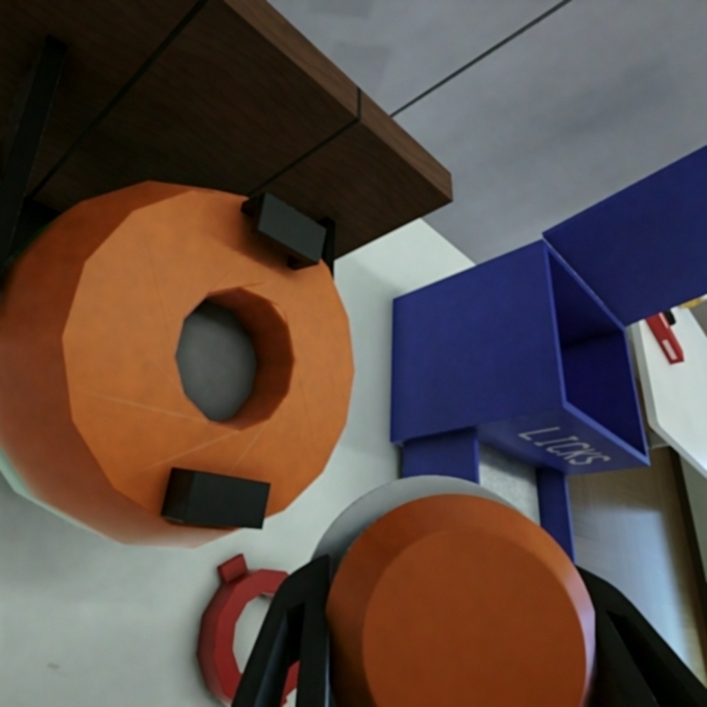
Query: Quick check: how far is the ring at (226, 598) from the spot at pixel (495, 411)?
1: 16.4 inches
2: 7.7 inches
Result: 2
Query: i need the depth for the ring at (226, 598)
1: 18.3 inches
2: 10.4 inches
3: 5.9 inches
Result: 2
Query: From where the camera stands, is the spot at pixel (523, 398) or the spot at pixel (74, 76) closer?
1: the spot at pixel (74, 76)
2: the spot at pixel (523, 398)
Result: 1
Query: Report the depth value at the spot at pixel (380, 222).
1: 35.7 inches
2: 5.4 inches
3: 10.1 inches
4: 19.0 inches
Result: 3
Query: What's the z-distance of the spot at pixel (249, 540) from the camera?
1: 51.1 inches
2: 24.5 inches
3: 11.7 inches
Result: 3
